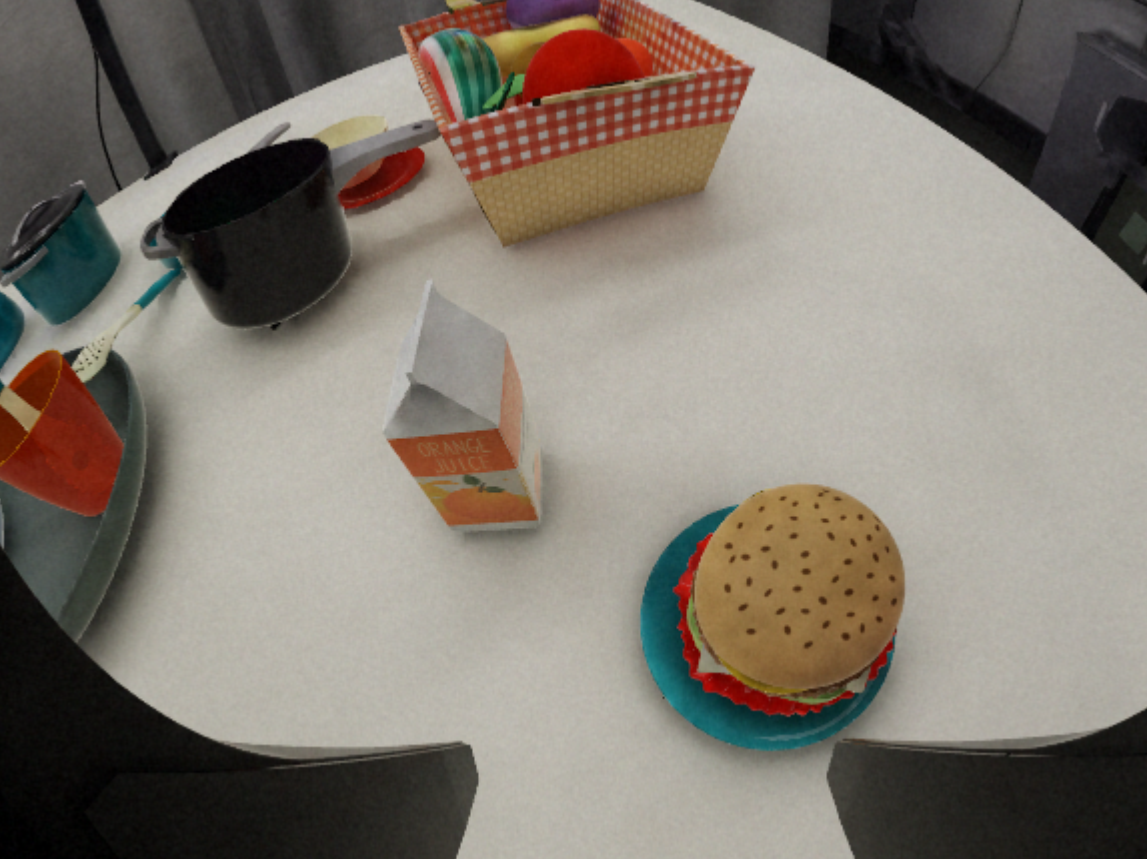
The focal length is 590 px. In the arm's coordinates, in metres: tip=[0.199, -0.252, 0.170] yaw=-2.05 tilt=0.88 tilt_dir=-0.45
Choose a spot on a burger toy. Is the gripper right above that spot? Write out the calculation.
Burger toy: at (797, 605)
Where the gripper would land: (655, 776)
Gap right in the image ≈ 0.039 m
Gap up in the image ≈ 0.044 m
Image right, in the arm's axes = (cos(yaw), sin(yaw)) = (cos(-2.05), sin(-2.05)) = (-0.461, -0.887)
Image up, in the arm's axes = (-sin(yaw), cos(yaw)) = (0.887, -0.461)
Move = gap right × image right + gap up × image up = 0.039 × (-0.461, -0.887) + 0.044 × (0.887, -0.461) = (0.021, -0.055) m
Goal = tip + move = (0.199, -0.252) + (0.021, -0.055) = (0.220, -0.307) m
Distance to move = √(0.021² + (-0.055)²) = 0.059 m
Lined up (within 0.02 m)? 0.059 ≥ 0.02, so no
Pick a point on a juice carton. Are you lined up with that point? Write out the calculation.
Juice carton: at (473, 397)
Where the gripper would land: (655, 776)
Gap right in the image ≈ -0.055 m
Gap up in the image ≈ 0.106 m
Image right, in the arm's axes = (cos(yaw), sin(yaw)) = (cos(-2.05), sin(-2.05)) = (-0.461, -0.887)
Image up, in the arm's axes = (-sin(yaw), cos(yaw)) = (0.887, -0.461)
Move = gap right × image right + gap up × image up = -0.055 × (-0.461, -0.887) + 0.106 × (0.887, -0.461) = (0.119, 0.000) m
Goal = tip + move = (0.199, -0.252) + (0.119, 0.000) = (0.318, -0.252) m
Distance to move = √(0.119² + 0.000²) = 0.119 m
Lined up (within 0.02 m)? 0.119 ≥ 0.02, so no
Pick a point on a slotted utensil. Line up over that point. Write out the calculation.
Slotted utensil: at (103, 341)
Where the gripper would land: (655, 776)
Gap right in the image ≈ -0.357 m
Gap up in the image ≈ 0.204 m
Image right, in the arm's axes = (cos(yaw), sin(yaw)) = (cos(-2.05), sin(-2.05)) = (-0.461, -0.887)
Image up, in the arm's axes = (-sin(yaw), cos(yaw)) = (0.887, -0.461)
Move = gap right × image right + gap up × image up = -0.357 × (-0.461, -0.887) + 0.204 × (0.887, -0.461) = (0.346, 0.223) m
Goal = tip + move = (0.199, -0.252) + (0.346, 0.223) = (0.545, -0.029) m
Distance to move = √(0.346² + 0.223²) = 0.412 m
Lined up to begin with (within 0.02 m)? 0.412 ≥ 0.02, so no
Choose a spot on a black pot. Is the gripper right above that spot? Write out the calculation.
Black pot: at (295, 229)
Where the gripper would land: (655, 776)
Gap right in the image ≈ -0.195 m
Gap up in the image ≈ 0.248 m
Image right, in the arm's axes = (cos(yaw), sin(yaw)) = (cos(-2.05), sin(-2.05)) = (-0.461, -0.887)
Image up, in the arm's axes = (-sin(yaw), cos(yaw)) = (0.887, -0.461)
Move = gap right × image right + gap up × image up = -0.195 × (-0.461, -0.887) + 0.248 × (0.887, -0.461) = (0.310, 0.059) m
Goal = tip + move = (0.199, -0.252) + (0.310, 0.059) = (0.509, -0.193) m
Distance to move = √(0.310² + 0.059²) = 0.316 m
Lined up (within 0.02 m)? 0.316 ≥ 0.02, so no
